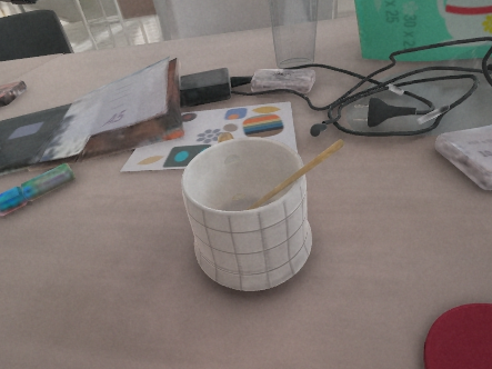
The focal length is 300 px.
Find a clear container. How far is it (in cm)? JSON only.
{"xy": [291, 27], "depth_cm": 47.0}
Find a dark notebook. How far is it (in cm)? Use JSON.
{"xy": [19, 139], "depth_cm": 44.8}
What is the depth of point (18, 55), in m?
1.405
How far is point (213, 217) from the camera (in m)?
0.168
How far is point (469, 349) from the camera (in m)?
0.156
